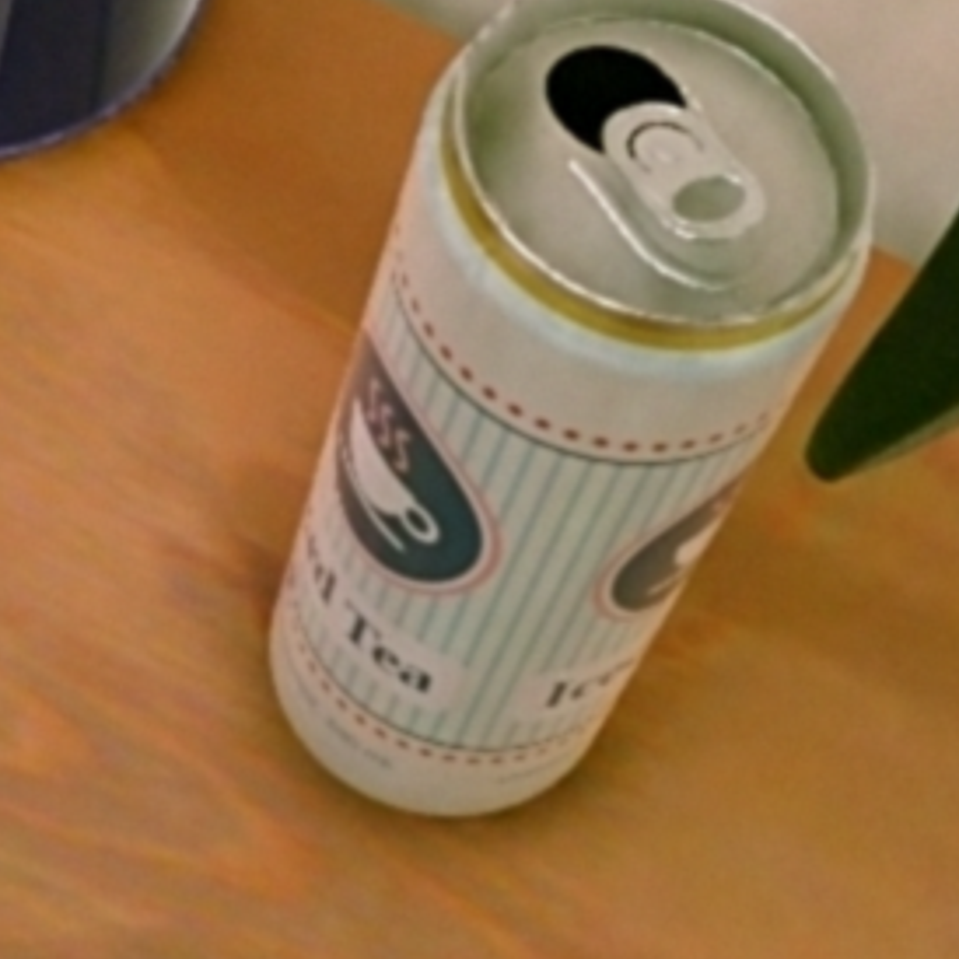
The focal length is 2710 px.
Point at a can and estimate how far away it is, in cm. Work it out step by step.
Position in the image: (477, 428)
Edges: (357, 337), (755, 458)
Apparent size = sqrt((755 - 357)^2 + (458 - 337)^2) = 416 px
Actual size: about 5.4 cm
Depth = focal length * actual size / apparent size = 2710 * 5.4 / 416 = 35.2 cm
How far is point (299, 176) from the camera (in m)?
0.48
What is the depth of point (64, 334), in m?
0.45
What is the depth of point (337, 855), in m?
0.42
